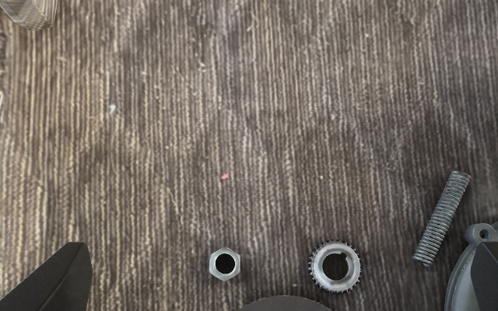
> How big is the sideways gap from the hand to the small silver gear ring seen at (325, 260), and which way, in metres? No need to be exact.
right 0.04
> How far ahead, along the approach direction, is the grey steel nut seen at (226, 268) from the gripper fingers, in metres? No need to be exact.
0.16
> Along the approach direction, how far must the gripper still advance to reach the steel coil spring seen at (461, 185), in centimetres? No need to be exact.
19
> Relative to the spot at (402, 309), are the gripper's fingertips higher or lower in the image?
higher
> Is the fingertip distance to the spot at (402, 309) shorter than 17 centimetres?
no
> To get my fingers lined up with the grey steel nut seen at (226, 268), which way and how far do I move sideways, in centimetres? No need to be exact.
left 2
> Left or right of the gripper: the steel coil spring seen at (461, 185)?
right
